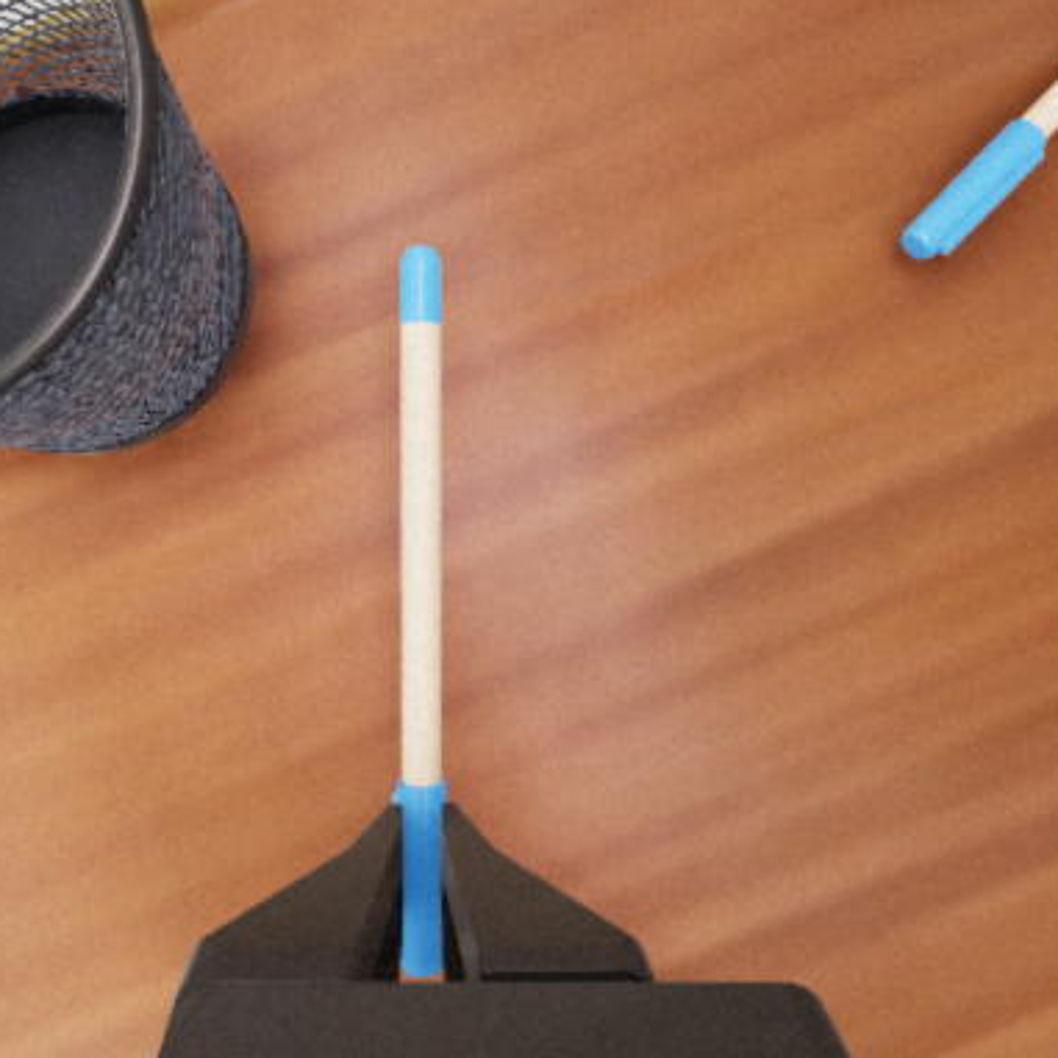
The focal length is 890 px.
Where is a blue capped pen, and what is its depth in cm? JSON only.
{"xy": [423, 592], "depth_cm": 17.0}
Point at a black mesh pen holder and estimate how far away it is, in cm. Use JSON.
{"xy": [43, 223], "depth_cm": 21.3}
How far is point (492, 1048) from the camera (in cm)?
9.0
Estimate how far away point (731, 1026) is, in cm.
9.1
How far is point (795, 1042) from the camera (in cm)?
8.8
